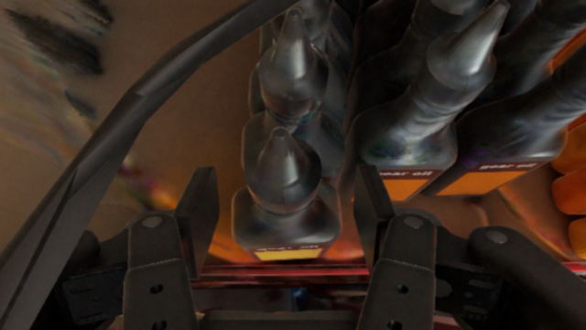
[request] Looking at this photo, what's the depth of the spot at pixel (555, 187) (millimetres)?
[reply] about 303 mm
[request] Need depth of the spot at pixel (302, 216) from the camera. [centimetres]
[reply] about 16.0 cm
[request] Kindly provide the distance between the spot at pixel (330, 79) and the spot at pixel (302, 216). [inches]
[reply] about 3.3 in
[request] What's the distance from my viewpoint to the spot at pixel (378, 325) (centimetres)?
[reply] about 6.1 cm
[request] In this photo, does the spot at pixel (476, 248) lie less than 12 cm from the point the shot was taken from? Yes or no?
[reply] yes
